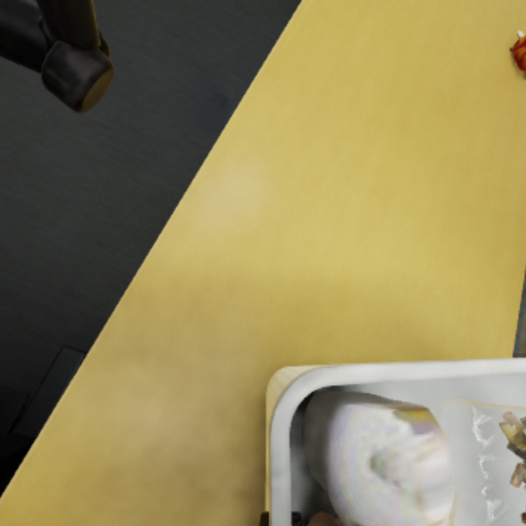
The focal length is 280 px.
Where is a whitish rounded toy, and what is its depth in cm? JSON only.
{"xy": [411, 482], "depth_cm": 11.5}
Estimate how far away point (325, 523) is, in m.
0.157
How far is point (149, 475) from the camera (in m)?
0.245
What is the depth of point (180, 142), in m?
1.116
